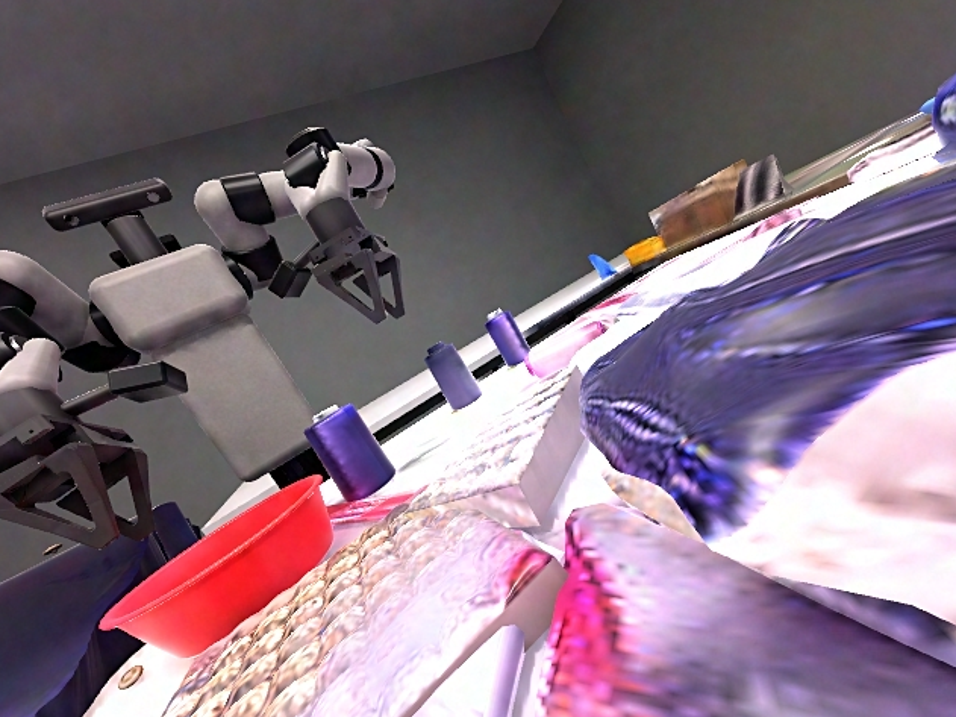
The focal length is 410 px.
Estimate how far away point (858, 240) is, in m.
0.142
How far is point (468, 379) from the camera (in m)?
0.575
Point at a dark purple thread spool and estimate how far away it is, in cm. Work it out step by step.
Pixel: (350, 476)
Endpoints: (322, 412), (375, 492)
Size in pixels = √((375 - 322)² + (492 - 412)²) = 96 px
True size ≈ 9.5 cm
Depth = focal length · true size / size in pixels = 410 · 9.5 / 96 = 40.6 cm
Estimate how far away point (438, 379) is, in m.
0.571
